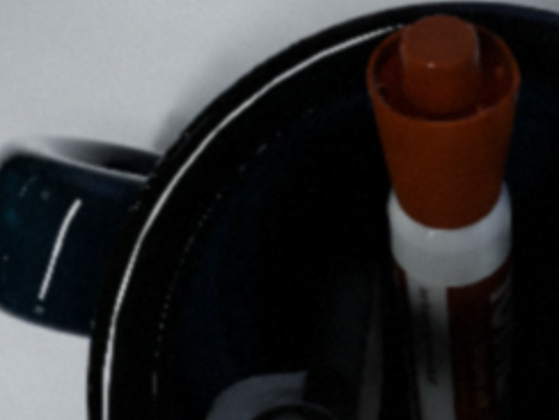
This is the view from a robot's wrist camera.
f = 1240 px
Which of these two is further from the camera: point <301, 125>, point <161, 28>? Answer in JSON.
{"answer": "point <161, 28>"}
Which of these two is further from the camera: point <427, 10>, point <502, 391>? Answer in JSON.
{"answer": "point <502, 391>"}
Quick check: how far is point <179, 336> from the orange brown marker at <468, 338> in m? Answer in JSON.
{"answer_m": 0.042}
